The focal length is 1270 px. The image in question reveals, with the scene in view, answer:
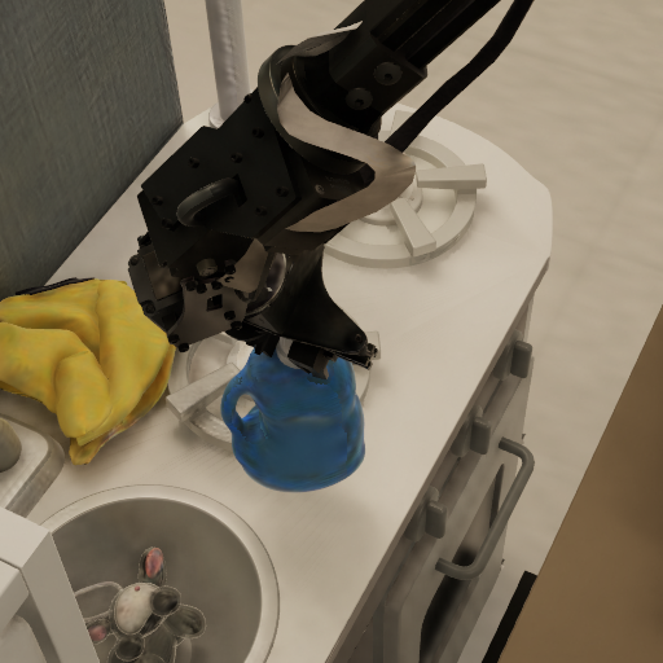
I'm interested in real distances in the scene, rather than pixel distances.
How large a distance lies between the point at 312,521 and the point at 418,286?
193 mm

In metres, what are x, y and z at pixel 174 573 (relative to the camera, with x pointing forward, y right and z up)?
(0.771, -0.095, -0.146)

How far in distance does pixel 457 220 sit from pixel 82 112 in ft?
0.862

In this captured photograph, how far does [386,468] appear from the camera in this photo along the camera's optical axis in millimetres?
762

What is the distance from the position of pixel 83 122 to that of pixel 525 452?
15.31 inches

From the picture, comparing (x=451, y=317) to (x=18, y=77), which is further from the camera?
(x=451, y=317)

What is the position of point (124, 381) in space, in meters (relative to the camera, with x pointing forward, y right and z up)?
(0.768, -0.125, -0.030)

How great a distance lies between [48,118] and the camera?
2.618 feet

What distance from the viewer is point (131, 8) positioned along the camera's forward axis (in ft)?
2.755

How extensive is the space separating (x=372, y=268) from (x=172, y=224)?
413 millimetres

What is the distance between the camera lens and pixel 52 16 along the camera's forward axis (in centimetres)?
76.4

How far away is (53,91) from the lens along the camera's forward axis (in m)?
0.793

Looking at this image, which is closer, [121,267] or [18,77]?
[18,77]

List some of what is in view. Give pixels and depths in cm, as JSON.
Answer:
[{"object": "plush toy", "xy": [154, 610], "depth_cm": 71.6}, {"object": "blue detergent bottle", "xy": [301, 447], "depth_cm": 67.4}]

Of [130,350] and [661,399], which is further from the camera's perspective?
[130,350]

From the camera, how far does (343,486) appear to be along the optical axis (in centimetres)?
75.5

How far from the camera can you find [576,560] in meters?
0.610

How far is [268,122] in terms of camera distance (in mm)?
428
